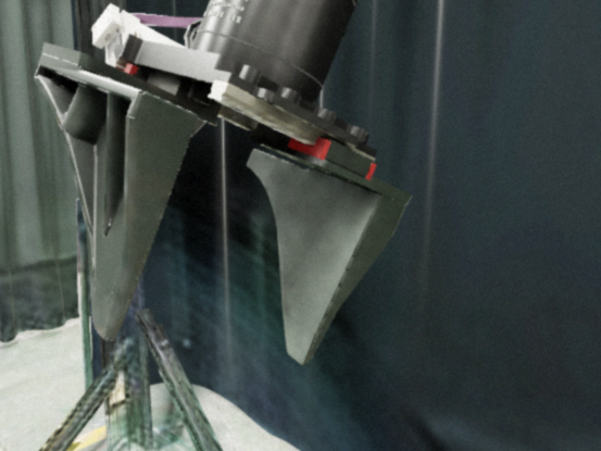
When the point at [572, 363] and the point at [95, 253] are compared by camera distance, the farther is the point at [572, 363].
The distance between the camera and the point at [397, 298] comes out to 137 cm.
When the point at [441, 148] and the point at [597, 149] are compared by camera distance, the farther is the point at [441, 148].
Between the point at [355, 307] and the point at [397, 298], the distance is 12 cm.
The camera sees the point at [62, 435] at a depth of 138 cm.
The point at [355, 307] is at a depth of 145 cm.
